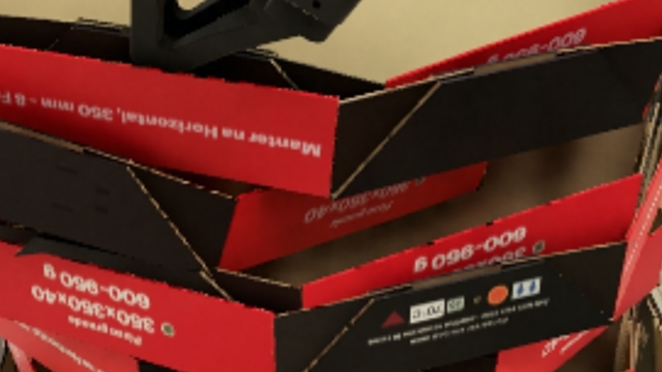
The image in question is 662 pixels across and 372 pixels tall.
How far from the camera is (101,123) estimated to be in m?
0.391

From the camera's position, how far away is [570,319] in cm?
45.0

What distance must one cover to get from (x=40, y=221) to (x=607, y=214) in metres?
0.217

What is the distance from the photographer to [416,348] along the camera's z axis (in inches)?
16.82

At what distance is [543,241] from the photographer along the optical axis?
1.445 feet

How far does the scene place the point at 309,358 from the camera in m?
0.414

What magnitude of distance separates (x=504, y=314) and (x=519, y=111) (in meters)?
0.080

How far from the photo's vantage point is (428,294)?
0.416 meters

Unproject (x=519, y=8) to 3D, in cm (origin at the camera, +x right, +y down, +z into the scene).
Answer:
(8.0, -7.5, 48.7)

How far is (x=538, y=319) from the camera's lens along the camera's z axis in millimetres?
444

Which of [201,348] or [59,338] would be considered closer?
[201,348]

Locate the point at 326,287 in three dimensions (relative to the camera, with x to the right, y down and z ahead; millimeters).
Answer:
(-2, 36, 402)

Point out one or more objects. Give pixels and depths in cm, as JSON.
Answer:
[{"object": "pizza box", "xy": [504, 302], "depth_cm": 43.2}]

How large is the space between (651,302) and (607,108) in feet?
0.774

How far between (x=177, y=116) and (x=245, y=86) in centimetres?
2.9

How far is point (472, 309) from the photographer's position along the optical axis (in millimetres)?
428
